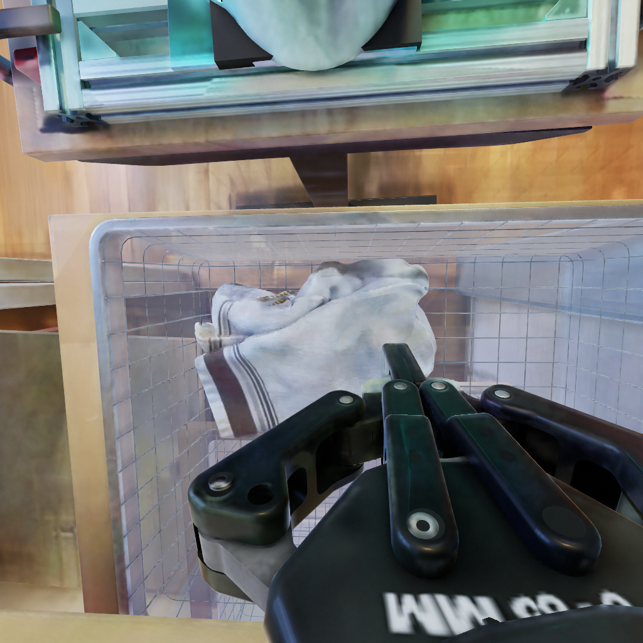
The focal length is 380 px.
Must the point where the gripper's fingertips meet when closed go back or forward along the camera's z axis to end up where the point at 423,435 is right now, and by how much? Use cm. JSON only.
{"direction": "back", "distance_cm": 7.7}

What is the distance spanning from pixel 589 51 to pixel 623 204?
12.8 cm

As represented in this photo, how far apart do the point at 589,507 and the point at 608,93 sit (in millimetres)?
414

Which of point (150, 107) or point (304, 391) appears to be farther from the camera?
point (304, 391)

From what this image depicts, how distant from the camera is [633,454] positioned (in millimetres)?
91

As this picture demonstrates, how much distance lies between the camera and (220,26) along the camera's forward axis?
0.31 metres

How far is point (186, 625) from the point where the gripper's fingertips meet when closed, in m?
0.23

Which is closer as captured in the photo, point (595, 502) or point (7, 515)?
point (595, 502)

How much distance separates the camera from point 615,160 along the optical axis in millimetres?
1120

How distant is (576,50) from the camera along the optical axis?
1.002 ft

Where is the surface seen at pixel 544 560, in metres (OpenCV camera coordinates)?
(0.040, 0.043, 0.068)

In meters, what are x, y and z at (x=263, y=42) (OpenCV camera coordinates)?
(-0.047, -0.224, 0.304)

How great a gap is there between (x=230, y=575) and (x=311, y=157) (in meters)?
0.51

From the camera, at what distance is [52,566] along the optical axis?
82.0 centimetres

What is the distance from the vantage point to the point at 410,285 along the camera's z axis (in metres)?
0.45

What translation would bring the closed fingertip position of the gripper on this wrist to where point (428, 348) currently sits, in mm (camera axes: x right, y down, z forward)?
(99, 15, 296)

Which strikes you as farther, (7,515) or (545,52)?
(7,515)

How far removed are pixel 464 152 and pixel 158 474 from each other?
1.17 metres

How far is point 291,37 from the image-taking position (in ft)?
0.94

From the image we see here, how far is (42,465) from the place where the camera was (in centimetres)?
79.3

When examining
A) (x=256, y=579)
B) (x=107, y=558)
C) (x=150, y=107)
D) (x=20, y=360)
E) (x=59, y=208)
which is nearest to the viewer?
(x=256, y=579)

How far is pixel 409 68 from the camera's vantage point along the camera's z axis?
0.32 metres

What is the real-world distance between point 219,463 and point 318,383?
13.73 inches

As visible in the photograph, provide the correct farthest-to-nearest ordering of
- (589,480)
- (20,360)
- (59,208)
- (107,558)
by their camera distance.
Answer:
1. (59,208)
2. (20,360)
3. (107,558)
4. (589,480)

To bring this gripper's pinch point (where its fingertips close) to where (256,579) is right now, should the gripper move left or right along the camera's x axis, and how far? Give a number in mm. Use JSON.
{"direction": "left", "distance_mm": 45}

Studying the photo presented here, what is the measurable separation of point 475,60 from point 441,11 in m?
0.07

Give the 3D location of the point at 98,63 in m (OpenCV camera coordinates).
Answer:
(-0.194, -0.226, 0.332)
